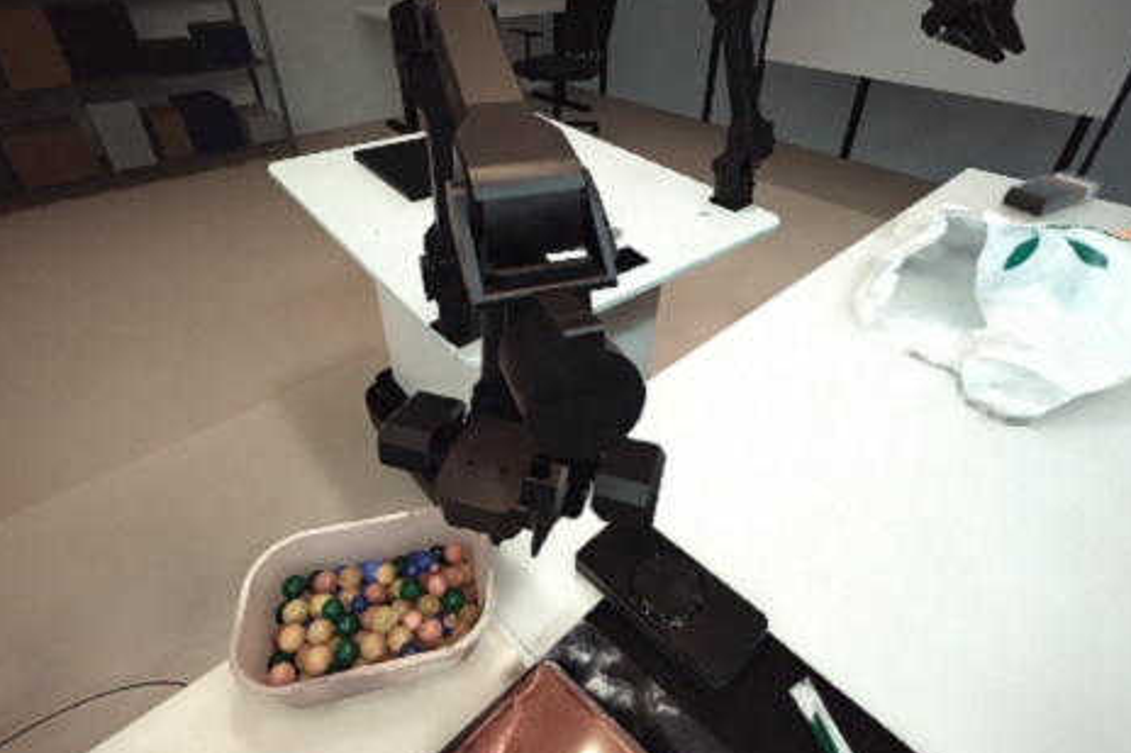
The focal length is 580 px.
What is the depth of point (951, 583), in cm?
47.6
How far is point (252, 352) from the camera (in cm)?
192.4
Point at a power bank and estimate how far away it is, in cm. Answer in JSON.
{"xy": [676, 595], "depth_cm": 44.0}
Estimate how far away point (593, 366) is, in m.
0.256
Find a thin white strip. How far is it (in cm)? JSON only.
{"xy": [805, 700], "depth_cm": 38.8}
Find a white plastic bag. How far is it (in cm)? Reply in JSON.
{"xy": [990, 305], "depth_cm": 71.5}
